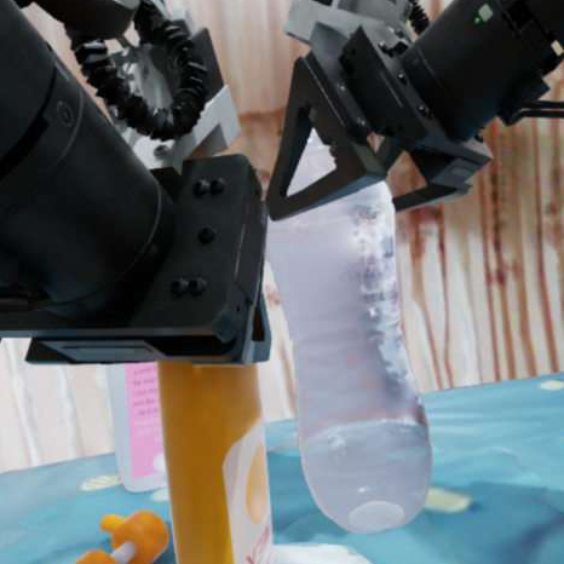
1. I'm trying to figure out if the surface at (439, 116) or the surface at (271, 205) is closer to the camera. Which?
surface at (439, 116)
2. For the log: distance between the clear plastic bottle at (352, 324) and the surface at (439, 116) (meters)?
0.118
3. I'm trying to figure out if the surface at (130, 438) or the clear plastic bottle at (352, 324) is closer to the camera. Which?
clear plastic bottle at (352, 324)
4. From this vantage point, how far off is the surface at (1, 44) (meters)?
0.109
